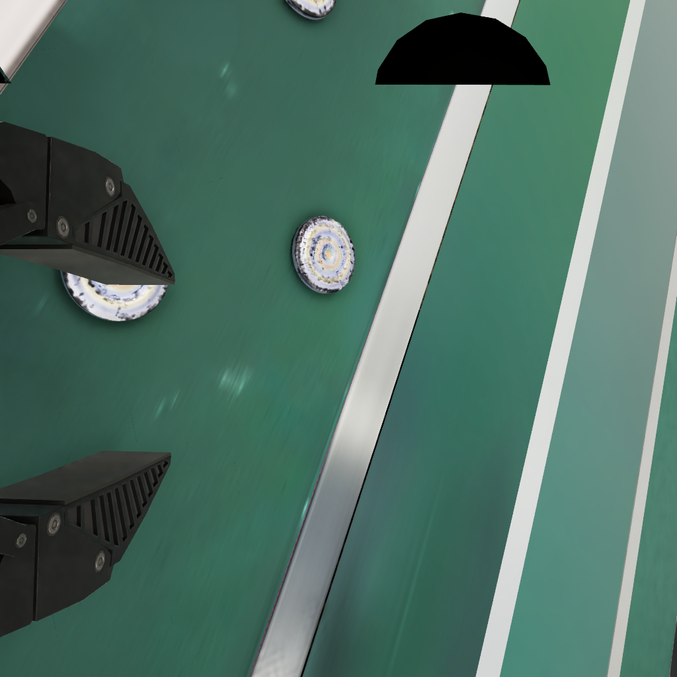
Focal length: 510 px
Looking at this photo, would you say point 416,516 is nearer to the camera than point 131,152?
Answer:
No.
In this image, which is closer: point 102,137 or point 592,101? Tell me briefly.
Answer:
Pretty sure it's point 102,137.
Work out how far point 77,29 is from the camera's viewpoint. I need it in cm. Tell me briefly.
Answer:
Somewhere near 23.3 centimeters.
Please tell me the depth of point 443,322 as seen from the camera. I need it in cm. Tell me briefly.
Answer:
It's 39.7 centimeters away.
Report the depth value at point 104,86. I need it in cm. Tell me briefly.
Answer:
I'd say 24.0 centimeters.
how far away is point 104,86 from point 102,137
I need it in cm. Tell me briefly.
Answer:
Roughly 2.4 centimeters in a straight line.
